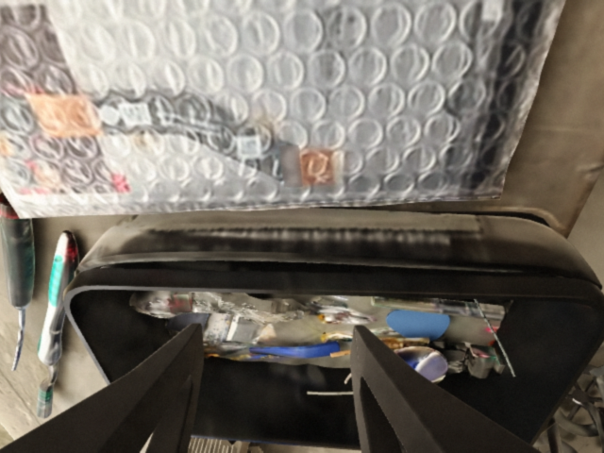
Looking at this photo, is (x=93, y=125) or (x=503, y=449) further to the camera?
(x=93, y=125)

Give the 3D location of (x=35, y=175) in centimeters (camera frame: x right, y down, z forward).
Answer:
(-9.7, -1.9, 14.0)

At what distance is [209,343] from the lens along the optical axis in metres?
0.220

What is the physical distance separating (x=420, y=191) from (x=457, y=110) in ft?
0.098

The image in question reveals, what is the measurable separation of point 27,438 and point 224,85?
0.098 m

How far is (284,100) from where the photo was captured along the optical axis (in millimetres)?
120

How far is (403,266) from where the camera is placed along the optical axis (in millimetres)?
138

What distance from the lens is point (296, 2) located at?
10.4 centimetres

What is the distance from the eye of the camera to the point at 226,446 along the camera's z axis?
0.286 metres

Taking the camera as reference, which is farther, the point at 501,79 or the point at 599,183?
the point at 599,183

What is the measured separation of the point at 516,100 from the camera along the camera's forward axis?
11.8 cm

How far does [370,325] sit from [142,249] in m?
0.117

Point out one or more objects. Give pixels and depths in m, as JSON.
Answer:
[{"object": "blue strip", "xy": [299, 350], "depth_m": 0.204}, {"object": "screwdriver", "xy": [16, 244], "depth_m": 0.181}]

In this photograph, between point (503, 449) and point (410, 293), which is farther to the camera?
point (410, 293)

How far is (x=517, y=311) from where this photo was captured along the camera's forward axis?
0.176 m

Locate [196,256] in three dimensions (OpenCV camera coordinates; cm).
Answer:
(-3.9, 1.1, 14.4)

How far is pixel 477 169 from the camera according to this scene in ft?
0.430

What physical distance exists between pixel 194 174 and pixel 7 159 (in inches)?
2.62
